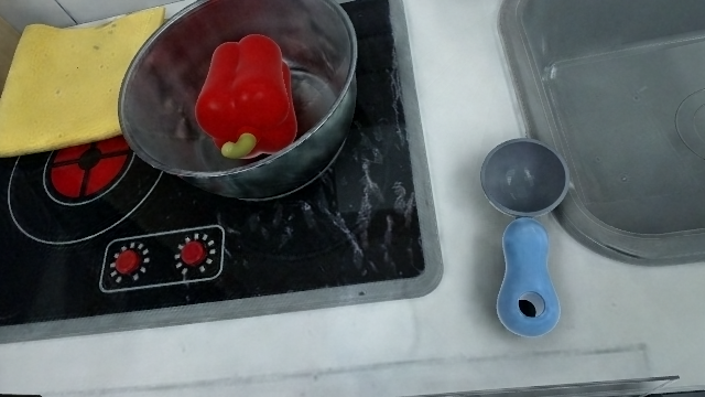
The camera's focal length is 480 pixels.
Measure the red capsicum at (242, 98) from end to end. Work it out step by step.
Actual size ≈ 6.1 cm
Edge pixels: (235, 42), (251, 157)
Apparent size = √((251 - 235)² + (157 - 42)²) = 116 px
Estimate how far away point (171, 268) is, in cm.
24.0
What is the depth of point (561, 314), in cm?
19.6
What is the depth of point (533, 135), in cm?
23.0
